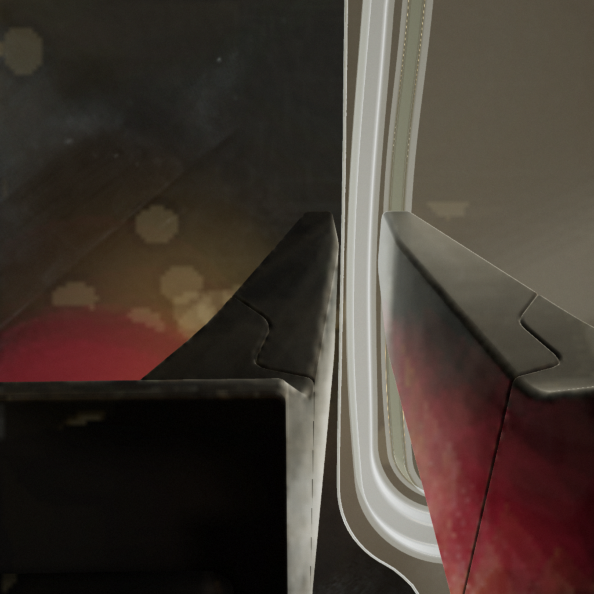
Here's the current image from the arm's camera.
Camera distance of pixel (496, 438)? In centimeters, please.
6.7 centimeters
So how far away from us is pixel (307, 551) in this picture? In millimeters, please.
69 millimeters
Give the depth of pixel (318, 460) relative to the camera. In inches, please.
3.0 inches
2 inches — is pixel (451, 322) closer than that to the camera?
Nope
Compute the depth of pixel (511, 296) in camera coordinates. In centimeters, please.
7.8 centimeters
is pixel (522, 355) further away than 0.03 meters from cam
Yep
